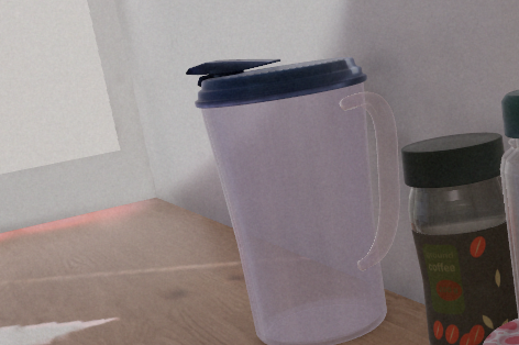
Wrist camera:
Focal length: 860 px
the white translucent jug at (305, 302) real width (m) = 0.135
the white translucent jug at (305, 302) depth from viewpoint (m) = 0.671
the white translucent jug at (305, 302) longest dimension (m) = 0.198
